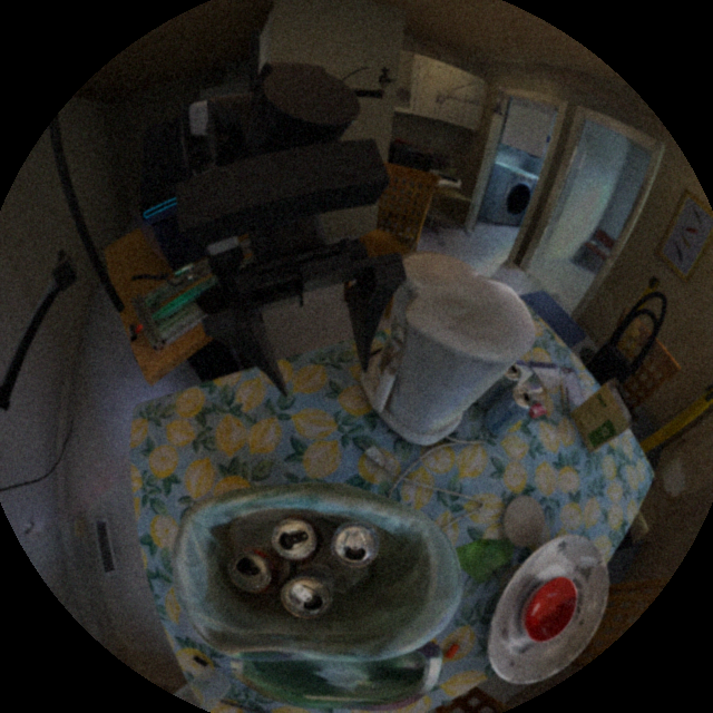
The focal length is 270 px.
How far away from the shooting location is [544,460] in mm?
486

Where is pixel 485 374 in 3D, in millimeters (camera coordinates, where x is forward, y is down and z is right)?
(298, 22, 157)

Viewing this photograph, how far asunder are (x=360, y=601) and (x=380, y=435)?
0.322 m

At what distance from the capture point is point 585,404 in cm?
51.3

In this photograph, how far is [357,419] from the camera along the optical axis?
21.22 inches

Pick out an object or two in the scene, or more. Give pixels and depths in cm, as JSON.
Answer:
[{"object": "drink can", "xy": [359, 538], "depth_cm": 24.3}, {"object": "chair", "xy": [655, 352], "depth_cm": 63.2}, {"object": "unplugged power cord", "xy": [374, 457], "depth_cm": 47.3}, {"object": "green napkin", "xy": [488, 564], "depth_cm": 34.7}, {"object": "red bowl", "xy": [541, 592], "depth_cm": 27.8}, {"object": "white coffee maker", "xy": [446, 361], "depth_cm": 29.8}]

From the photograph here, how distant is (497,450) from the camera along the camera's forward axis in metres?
0.505

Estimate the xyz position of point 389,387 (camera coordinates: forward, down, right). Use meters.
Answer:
(0.417, 0.049, 0.052)

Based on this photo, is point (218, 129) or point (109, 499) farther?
point (109, 499)

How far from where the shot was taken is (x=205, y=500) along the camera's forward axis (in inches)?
9.17

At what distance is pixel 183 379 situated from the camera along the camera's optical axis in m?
1.397

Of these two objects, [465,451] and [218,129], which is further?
[465,451]

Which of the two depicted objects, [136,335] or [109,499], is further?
[109,499]

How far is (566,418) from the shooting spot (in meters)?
0.559

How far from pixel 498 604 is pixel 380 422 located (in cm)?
43.6

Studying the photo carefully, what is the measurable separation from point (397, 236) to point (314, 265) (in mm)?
1809

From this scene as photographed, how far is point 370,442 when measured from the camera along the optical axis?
0.508m

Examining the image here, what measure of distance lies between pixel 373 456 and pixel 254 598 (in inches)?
12.82
